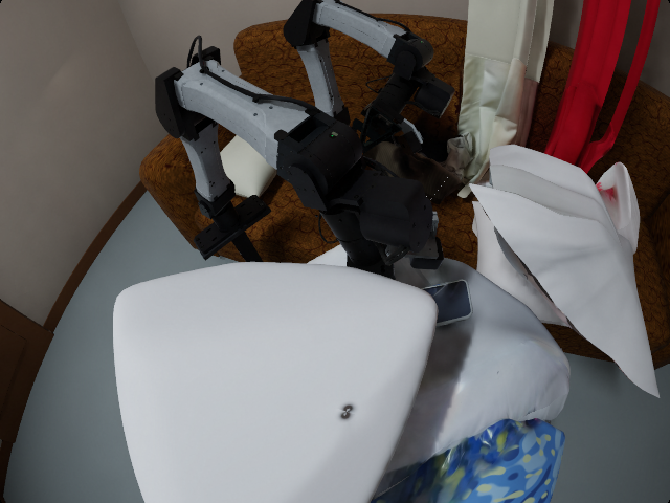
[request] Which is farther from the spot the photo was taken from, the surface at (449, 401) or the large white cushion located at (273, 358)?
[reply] The surface at (449, 401)
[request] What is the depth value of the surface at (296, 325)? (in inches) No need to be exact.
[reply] About 9 inches
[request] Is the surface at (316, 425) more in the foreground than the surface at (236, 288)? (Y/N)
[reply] Y
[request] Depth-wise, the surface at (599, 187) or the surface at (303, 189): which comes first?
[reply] The surface at (303, 189)
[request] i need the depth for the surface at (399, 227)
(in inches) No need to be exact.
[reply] About 10 inches
